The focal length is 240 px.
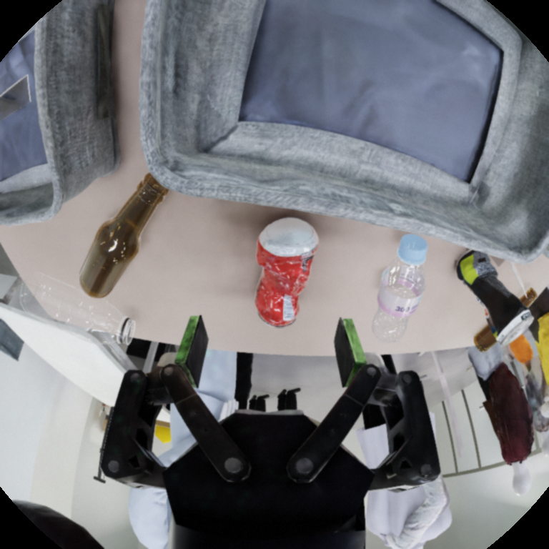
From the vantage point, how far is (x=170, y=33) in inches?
3.12

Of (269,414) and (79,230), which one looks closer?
(269,414)

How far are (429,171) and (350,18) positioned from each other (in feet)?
0.48

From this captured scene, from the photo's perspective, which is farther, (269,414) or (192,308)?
(192,308)

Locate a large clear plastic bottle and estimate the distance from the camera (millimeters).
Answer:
(83,314), 270 millimeters

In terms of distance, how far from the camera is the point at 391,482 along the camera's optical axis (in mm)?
63

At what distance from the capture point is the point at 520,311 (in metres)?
0.16

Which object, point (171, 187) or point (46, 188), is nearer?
point (171, 187)

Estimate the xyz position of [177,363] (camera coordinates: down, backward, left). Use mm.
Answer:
(46, -111, 50)

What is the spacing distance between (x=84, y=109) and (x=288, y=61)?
0.15m

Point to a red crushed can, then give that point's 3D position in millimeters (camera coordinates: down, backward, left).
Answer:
(292,236), at (-31, -198, -15)

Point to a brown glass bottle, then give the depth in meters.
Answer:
(101, 259), 0.197 meters

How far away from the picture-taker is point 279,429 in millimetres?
85

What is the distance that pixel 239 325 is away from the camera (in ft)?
1.19

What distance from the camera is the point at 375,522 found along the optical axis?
426mm

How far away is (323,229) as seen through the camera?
239 millimetres

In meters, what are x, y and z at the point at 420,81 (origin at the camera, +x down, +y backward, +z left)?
(-0.154, -0.121, -0.117)

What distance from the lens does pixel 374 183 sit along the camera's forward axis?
181mm

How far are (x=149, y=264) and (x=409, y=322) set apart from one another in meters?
0.41

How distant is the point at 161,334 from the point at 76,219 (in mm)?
254
